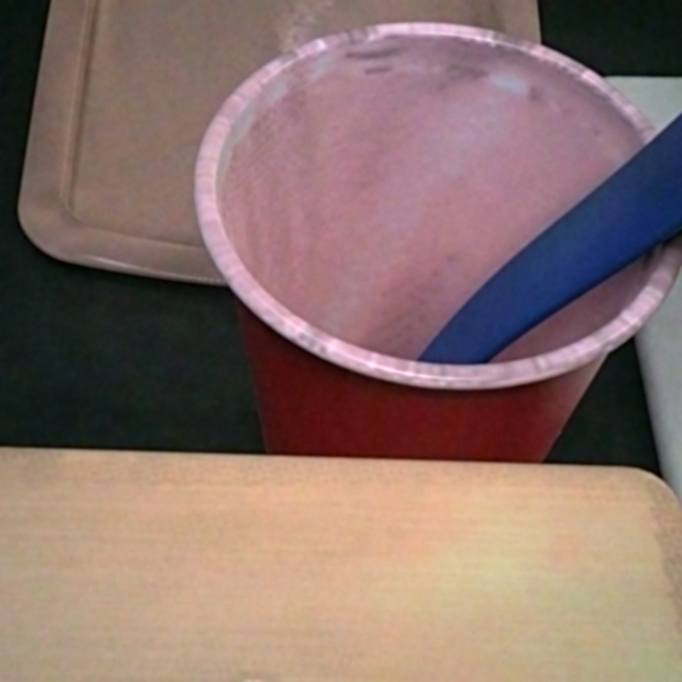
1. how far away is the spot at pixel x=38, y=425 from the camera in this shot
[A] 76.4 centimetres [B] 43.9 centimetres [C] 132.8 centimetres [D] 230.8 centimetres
[B]
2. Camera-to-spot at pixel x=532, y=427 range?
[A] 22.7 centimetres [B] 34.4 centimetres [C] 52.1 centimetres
[B]
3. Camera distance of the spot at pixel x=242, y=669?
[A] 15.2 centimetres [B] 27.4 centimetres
[B]
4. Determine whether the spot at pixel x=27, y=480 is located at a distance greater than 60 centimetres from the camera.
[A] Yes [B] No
[B]
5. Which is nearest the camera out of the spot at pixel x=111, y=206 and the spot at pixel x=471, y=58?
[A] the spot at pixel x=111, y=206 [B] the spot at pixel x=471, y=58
[B]
